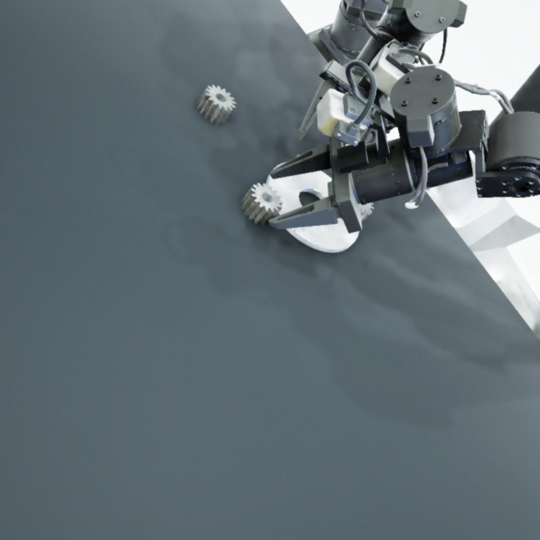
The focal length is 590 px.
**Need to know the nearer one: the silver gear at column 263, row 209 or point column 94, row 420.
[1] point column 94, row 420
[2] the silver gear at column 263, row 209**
[1]

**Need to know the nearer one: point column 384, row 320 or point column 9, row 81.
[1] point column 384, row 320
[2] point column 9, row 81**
[2]

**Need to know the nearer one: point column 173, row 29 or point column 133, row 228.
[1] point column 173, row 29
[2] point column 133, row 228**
[2]

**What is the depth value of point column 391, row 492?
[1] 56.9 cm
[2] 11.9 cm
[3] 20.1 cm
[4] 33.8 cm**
[1]

